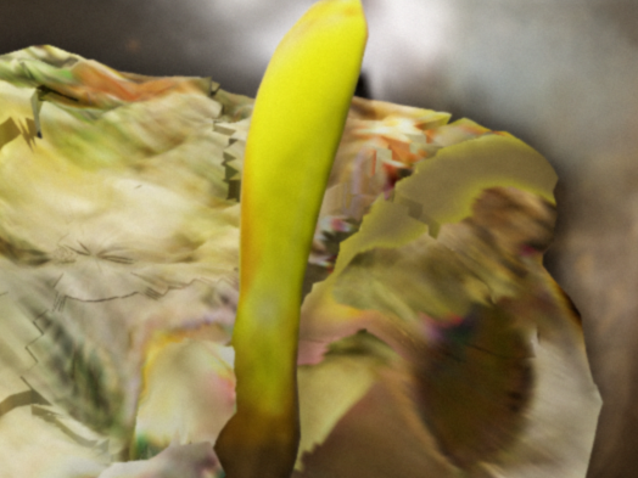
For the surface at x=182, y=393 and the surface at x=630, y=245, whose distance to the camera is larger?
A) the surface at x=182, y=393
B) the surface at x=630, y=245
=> B
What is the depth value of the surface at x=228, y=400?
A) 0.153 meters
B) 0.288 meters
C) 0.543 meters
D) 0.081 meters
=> B
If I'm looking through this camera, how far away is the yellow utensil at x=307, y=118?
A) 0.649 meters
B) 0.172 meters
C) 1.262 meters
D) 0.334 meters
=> D
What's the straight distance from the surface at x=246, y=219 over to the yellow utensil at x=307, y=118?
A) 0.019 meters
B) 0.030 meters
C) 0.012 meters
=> B
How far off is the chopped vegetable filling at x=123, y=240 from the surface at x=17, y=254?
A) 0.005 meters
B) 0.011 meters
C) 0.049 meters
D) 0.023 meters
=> D
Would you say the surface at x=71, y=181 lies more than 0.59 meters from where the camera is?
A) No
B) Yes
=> A
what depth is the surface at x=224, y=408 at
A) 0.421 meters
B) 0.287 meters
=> B
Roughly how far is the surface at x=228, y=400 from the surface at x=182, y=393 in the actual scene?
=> 0.009 meters.
